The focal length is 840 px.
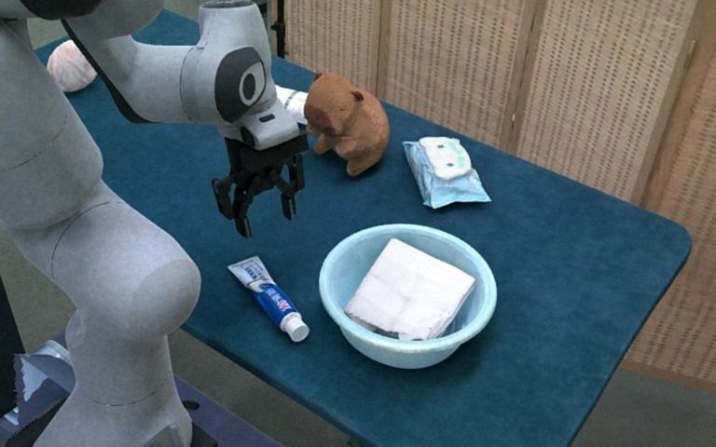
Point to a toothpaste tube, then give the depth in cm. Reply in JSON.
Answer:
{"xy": [279, 304], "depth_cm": 126.1}

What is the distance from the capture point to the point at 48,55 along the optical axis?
1857mm

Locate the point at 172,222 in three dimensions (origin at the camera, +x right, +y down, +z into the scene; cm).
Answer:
(-32.1, -0.2, 144.8)

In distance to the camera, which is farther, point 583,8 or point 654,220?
point 583,8

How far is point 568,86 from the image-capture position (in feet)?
6.537

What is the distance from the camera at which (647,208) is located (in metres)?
1.833

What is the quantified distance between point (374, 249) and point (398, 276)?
72 mm

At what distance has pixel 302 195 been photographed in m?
1.520

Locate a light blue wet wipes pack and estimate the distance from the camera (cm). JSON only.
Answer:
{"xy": [439, 171], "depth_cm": 150.2}

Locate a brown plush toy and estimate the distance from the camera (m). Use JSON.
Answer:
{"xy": [341, 104], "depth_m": 1.461}

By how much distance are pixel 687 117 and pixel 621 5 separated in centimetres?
28.0

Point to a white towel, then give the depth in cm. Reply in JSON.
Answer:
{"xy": [410, 287], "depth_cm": 127.5}

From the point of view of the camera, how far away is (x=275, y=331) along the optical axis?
1266 mm

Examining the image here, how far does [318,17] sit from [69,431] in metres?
1.911

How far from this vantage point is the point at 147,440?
0.995m

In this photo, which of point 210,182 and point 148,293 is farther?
point 210,182

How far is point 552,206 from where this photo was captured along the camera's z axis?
60.13 inches

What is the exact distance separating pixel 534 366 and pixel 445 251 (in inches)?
8.80

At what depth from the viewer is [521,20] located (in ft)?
6.873

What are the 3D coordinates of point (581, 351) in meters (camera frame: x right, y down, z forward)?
(0.336, 0.193, 1.263)

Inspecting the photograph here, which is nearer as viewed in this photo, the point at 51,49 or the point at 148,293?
the point at 148,293
